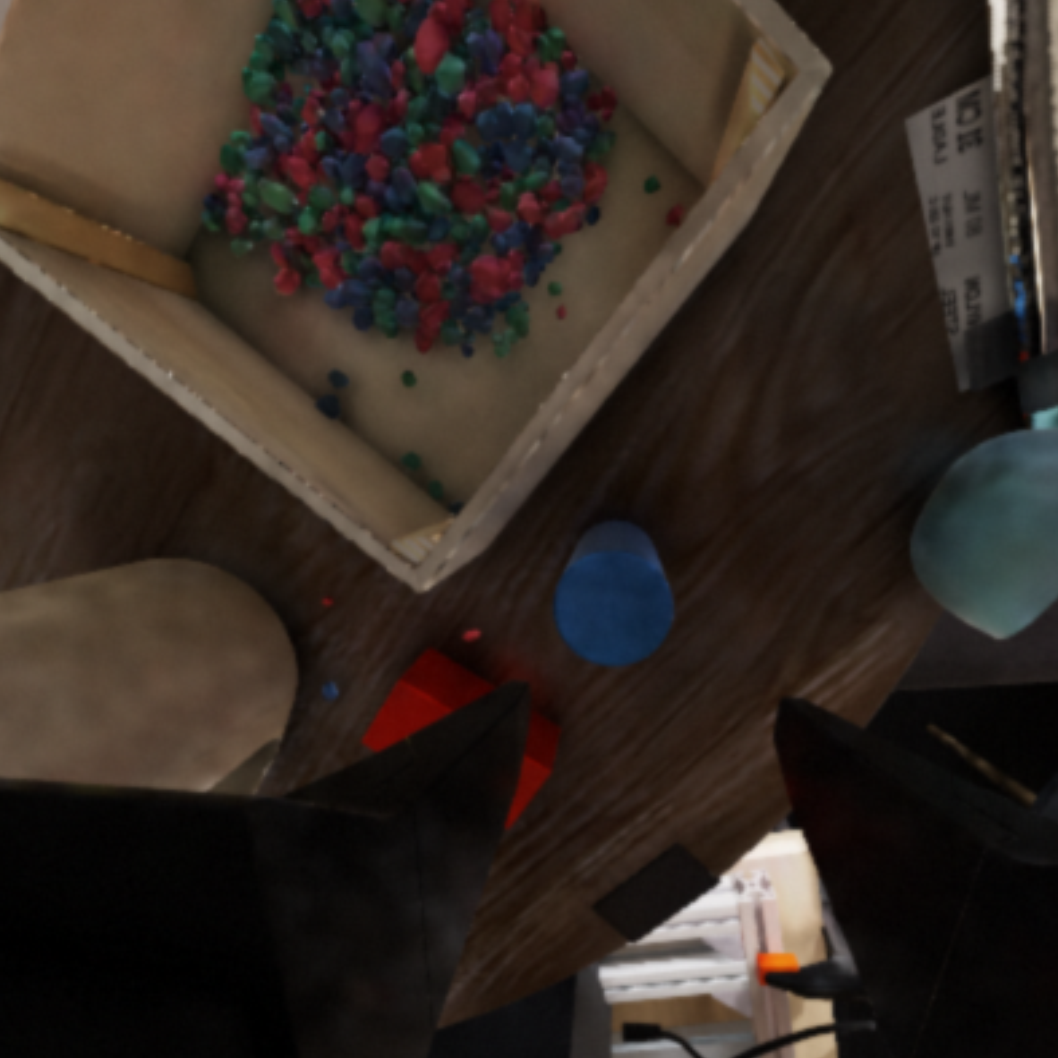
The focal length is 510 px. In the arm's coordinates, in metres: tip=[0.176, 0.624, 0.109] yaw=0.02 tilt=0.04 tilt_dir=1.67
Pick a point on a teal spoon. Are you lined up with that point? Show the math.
Teal spoon: at (986, 508)
Spot straight below the gripper: (637, 605)
Offset right in the image ≈ 0.084 m
Offset up in the image ≈ 0.042 m
Image right, in the arm's axes = (cos(yaw), sin(yaw)) = (cos(0.02), sin(0.02)) = (1.000, 0.020)
Image up, in the arm's axes = (-sin(yaw), cos(yaw)) = (-0.020, 1.000)
Move = offset right × image right + offset up × image up = 0.084 × (1.000, 0.020) + 0.042 × (-0.020, 1.000) = (0.083, 0.044) m
New position = tip + move = (0.176, 0.624) + (0.083, 0.044) = (0.259, 0.668) m
Length of the move = √(0.083² + 0.044²) = 0.094 m
Lined up (within 0.02 m)? 0.094 ≥ 0.02, so no
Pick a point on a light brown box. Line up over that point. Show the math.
Light brown box: at (275, 106)
Spot straight below the gripper: (637, 605)
Offset right in the image ≈ -0.113 m
Offset up in the image ≈ 0.144 m
Image right, in the arm's axes = (cos(yaw), sin(yaw)) = (cos(0.02), sin(0.02)) = (1.000, 0.020)
Image up, in the arm's axes = (-sin(yaw), cos(yaw)) = (-0.020, 1.000)
Move = offset right × image right + offset up × image up = -0.113 × (1.000, 0.020) + 0.144 × (-0.020, 1.000) = (-0.116, 0.142) m
New position = tip + move = (0.176, 0.624) + (-0.116, 0.142) = (0.060, 0.766) m
Length of the move = √((-0.116)² + 0.142²) = 0.183 m
Already lined up (within 0.02 m)? 0.183 ≥ 0.02, so no
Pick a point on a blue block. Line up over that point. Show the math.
Blue block: at (602, 575)
Spot straight below the gripper: (637, 605)
Offset right in the image ≈ -0.012 m
Offset up in the image ≈ 0.024 m
Image right, in the arm's axes = (cos(yaw), sin(yaw)) = (cos(0.02), sin(0.02)) = (1.000, 0.020)
Image up, in the arm's axes = (-sin(yaw), cos(yaw)) = (-0.020, 1.000)
Move = offset right × image right + offset up × image up = -0.012 × (1.000, 0.020) + 0.024 × (-0.020, 1.000) = (-0.012, 0.024) m
New position = tip + move = (0.176, 0.624) + (-0.012, 0.024) = (0.164, 0.648) m
Length of the move = √((-0.012)² + 0.024²) = 0.027 m
Already lined up (within 0.02 m)? 0.027 ≥ 0.02, so no
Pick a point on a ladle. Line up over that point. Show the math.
Ladle: at (1029, 269)
Spot straight below the gripper: (637, 605)
Offset right in the image ≈ 0.100 m
Offset up in the image ≈ 0.105 m
Image right, in the arm's axes = (cos(yaw), sin(yaw)) = (cos(0.02), sin(0.02)) = (1.000, 0.020)
Image up, in the arm's axes = (-sin(yaw), cos(yaw)) = (-0.020, 1.000)
Move = offset right × image right + offset up × image up = 0.100 × (1.000, 0.020) + 0.105 × (-0.020, 1.000) = (0.098, 0.107) m
New position = tip + move = (0.176, 0.624) + (0.098, 0.107) = (0.274, 0.731) m
Length of the move = √(0.098² + 0.107²) = 0.145 m
Already lined up (within 0.02 m)? 0.145 ≥ 0.02, so no
